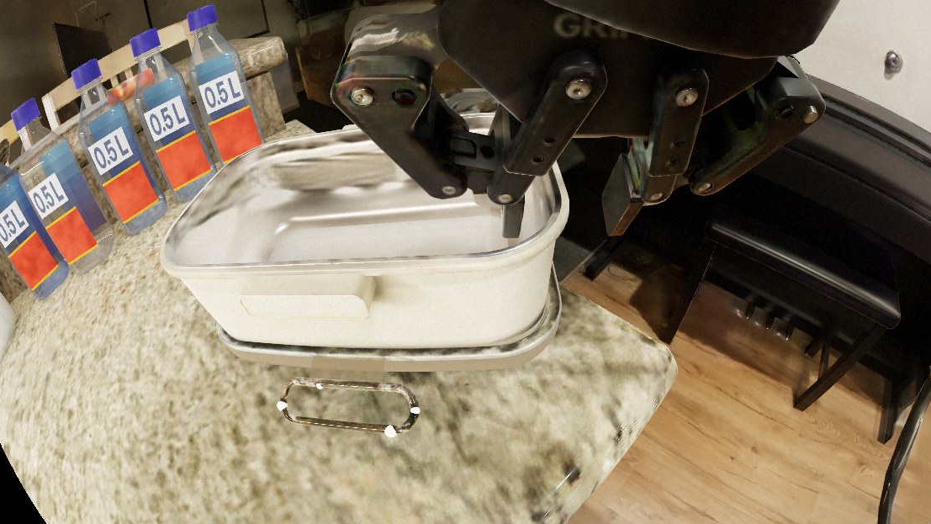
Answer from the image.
Determine the lateral and vertical displacement of the end effector required to align it with the water bottle at pixel 230,122 in the gripper frame. (in centimeters) No need to be exact. Answer: 29 cm left, 14 cm up.
Determine the lateral and vertical displacement of the end effector required to align it with the spot at pixel 573,304 in the gripper frame. (in centimeters) No need to be exact. Answer: 1 cm right, 3 cm down.
Determine the lateral and vertical displacement of the end effector required to align it with the spot at pixel 169,203 in the gripper frame. (in centimeters) No need to be exact. Answer: 38 cm left, 7 cm up.
Determine the lateral and vertical displacement of the end effector required to align it with the spot at pixel 388,190 in the gripper frame. (in centimeters) No need to be exact. Answer: 10 cm left, 4 cm up.
find the forward offset of the water bottle at pixel 230,122 from the fingertips along the approach axis
(in centimeters) No need to be exact. Answer: 7 cm.
In the direction the fingers point, how far is the spot at pixel 388,190 ahead of the jaws? (in centimeters) No need to be exact. Answer: 4 cm.
